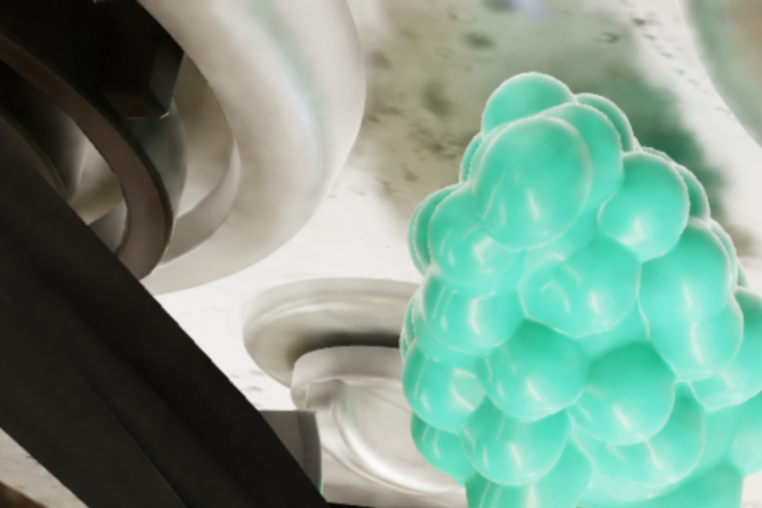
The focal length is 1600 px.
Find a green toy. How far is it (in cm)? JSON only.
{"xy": [566, 397], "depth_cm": 14.9}
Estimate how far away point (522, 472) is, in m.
0.156
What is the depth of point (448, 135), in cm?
17.3
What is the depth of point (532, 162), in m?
0.127
